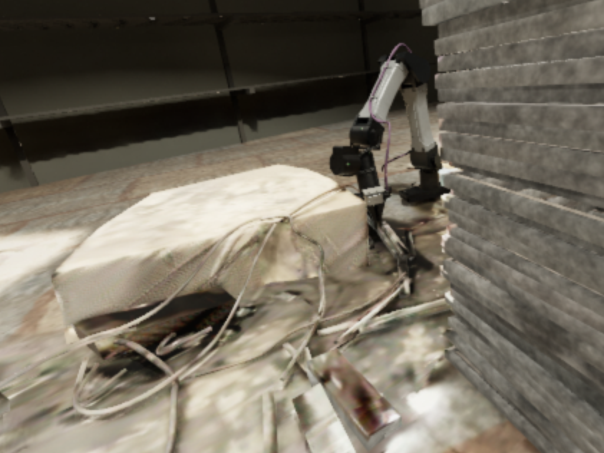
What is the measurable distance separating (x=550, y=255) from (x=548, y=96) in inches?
5.51

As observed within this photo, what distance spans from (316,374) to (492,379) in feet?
0.788

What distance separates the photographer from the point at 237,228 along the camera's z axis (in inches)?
30.93

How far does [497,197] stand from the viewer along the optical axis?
353 mm

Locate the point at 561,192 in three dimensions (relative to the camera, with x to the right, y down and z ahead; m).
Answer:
(0.230, -0.030, 0.294)

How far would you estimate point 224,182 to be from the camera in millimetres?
1249

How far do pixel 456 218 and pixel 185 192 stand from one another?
37.21 inches

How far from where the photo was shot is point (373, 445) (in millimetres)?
433

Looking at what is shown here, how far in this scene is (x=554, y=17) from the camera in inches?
9.65

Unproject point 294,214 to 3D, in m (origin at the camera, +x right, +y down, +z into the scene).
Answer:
(-0.011, -0.029, 0.831)

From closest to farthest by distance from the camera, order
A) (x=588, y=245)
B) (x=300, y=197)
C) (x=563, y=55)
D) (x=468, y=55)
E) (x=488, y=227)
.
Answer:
(x=563, y=55) < (x=588, y=245) < (x=468, y=55) < (x=488, y=227) < (x=300, y=197)

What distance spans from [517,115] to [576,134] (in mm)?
58

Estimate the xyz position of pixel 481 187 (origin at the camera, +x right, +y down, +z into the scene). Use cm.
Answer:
(19.8, -4.3, 37.6)

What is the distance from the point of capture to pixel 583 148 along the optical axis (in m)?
0.252

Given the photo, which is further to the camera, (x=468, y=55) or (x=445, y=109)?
(x=445, y=109)

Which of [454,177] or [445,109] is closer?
[445,109]

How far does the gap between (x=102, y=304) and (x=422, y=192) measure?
35.09 inches

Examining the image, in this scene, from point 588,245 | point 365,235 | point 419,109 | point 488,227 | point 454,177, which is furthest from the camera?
point 419,109

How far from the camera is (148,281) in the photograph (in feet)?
2.577

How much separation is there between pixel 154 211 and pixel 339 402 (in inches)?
30.45

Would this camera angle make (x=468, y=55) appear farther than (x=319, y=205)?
No

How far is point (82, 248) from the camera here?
85.7cm

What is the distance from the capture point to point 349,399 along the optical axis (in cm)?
47.8
